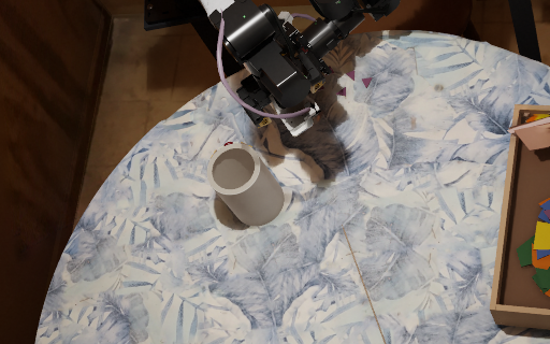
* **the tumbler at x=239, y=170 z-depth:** 2.13 m
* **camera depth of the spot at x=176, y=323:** 2.10 m
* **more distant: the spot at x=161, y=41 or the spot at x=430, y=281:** The spot at x=161, y=41
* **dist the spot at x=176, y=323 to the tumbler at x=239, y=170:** 0.29 m
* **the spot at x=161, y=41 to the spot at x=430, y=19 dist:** 0.99 m
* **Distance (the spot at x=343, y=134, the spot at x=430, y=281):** 0.33 m
